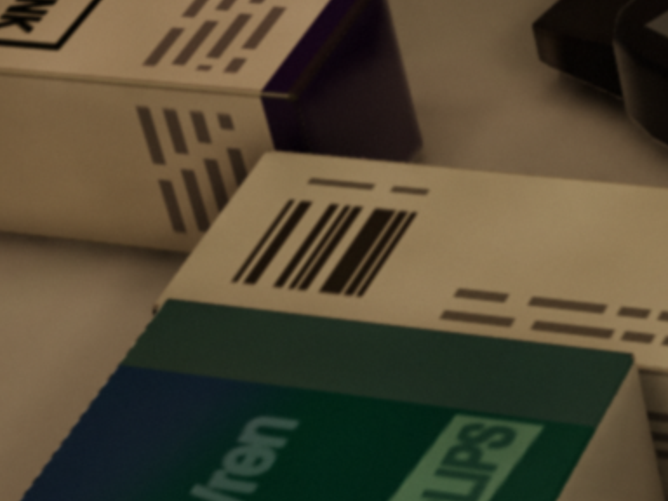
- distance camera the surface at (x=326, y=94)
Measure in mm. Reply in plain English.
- Approximately 503 mm.
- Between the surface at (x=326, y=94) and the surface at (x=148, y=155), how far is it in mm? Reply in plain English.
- Straight line: 33 mm.
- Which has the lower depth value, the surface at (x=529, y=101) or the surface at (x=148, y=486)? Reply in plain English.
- It's the surface at (x=148, y=486).
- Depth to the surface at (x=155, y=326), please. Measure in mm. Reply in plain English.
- Estimated at 461 mm.
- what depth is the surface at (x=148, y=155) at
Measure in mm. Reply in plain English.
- I'd estimate 516 mm.
